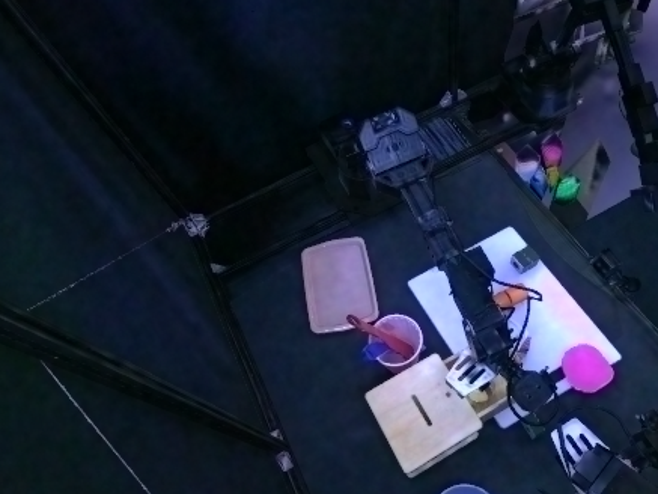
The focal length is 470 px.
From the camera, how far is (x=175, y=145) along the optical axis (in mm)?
1048

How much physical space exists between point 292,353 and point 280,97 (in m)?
0.570

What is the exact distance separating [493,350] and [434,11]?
0.792 m

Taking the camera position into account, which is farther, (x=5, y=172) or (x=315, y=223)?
(x=315, y=223)

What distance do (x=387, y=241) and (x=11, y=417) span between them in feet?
2.775

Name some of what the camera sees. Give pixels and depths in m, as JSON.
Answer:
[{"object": "tray", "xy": [344, 283], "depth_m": 1.056}, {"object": "pink slab", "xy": [586, 374], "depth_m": 0.826}]

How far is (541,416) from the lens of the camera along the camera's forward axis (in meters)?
0.818

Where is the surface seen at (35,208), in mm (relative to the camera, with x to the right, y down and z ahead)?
(-296, -36, 534)

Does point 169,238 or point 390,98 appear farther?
point 390,98

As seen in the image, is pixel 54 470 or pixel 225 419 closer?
pixel 54 470

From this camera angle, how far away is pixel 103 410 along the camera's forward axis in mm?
436

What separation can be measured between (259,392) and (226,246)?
0.388 m

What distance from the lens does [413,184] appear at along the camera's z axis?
2.361 ft

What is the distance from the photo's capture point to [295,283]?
42.89 inches

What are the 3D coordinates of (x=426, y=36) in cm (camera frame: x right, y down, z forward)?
(23.5, -47.9, 110.1)

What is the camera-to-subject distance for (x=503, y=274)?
0.978 meters

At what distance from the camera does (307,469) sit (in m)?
0.871

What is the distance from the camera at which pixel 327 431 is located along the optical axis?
2.950 ft
